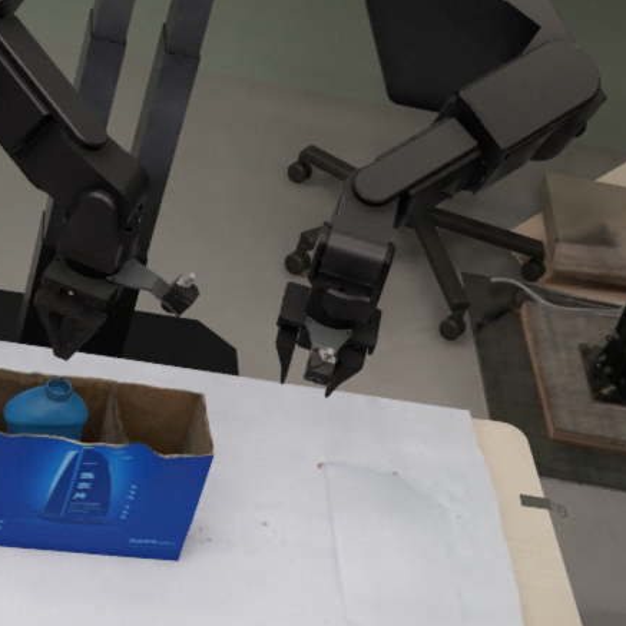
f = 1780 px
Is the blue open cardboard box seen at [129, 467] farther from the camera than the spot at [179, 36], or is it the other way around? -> spot at [179, 36]
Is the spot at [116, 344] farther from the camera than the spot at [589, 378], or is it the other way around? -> spot at [589, 378]
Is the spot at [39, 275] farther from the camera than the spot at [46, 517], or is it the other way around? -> spot at [39, 275]
